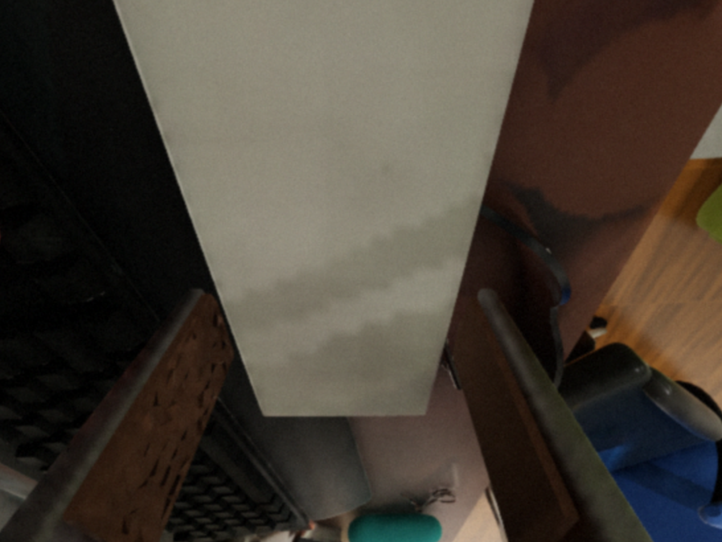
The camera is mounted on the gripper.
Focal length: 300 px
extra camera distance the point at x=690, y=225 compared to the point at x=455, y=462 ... 67.8cm
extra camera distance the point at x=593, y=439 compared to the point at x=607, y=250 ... 66.3cm
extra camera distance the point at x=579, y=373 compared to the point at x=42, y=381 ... 57.1cm
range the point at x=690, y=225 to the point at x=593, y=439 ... 74.3cm
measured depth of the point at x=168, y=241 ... 11.7cm
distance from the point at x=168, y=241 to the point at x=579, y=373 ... 87.1cm
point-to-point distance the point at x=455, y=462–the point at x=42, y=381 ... 30.4cm
